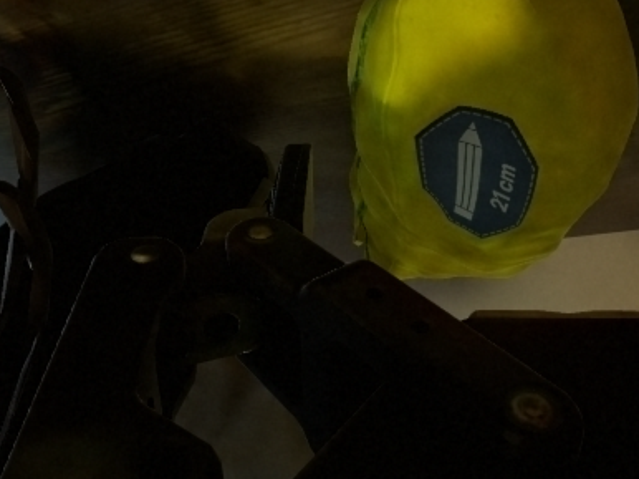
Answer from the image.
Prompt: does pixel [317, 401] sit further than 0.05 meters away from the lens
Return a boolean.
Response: True

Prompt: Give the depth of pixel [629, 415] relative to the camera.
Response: 0.086 meters

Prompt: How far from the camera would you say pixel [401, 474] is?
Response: 0.081 meters

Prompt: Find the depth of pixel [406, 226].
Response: 0.219 meters

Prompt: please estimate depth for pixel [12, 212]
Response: 0.101 meters

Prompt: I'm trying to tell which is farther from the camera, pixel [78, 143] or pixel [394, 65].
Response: Pixel [78, 143]

